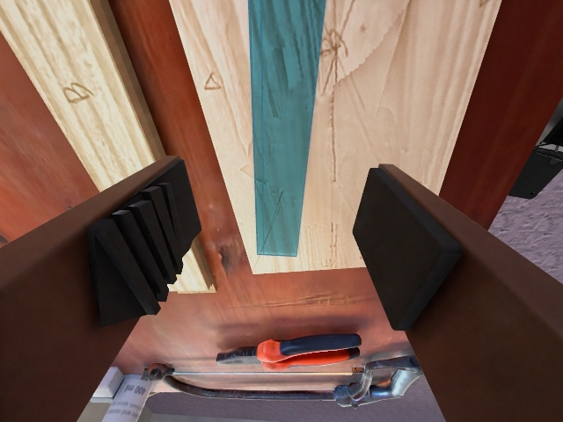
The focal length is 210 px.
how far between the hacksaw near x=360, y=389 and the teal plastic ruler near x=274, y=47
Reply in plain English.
As the crow flies, the hacksaw near x=360, y=389 to the teal plastic ruler near x=274, y=47 is 18.2 in.
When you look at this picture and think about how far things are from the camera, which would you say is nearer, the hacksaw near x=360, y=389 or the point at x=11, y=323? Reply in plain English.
In this photo, of the hacksaw near x=360, y=389 and the point at x=11, y=323, the one closer to the camera is the point at x=11, y=323.
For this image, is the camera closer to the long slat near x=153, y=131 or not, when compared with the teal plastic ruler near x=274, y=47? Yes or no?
no
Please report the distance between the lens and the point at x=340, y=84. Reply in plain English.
The point at x=340, y=84 appears at a camera distance of 4.1 in.
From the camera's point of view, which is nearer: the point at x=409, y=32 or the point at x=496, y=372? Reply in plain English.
Depth-wise, of the point at x=409, y=32 and the point at x=496, y=372, the nearer is the point at x=496, y=372.
